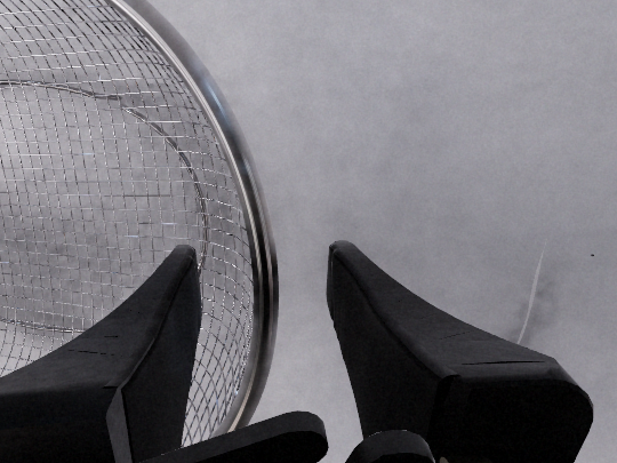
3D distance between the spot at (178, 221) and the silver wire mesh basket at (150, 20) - 0.105 meters
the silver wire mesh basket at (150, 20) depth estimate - 0.087 meters
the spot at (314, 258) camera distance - 0.172 meters
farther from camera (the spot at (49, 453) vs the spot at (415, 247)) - The spot at (415, 247)
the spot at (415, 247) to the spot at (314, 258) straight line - 0.040 meters
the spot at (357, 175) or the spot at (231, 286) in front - The spot at (357, 175)
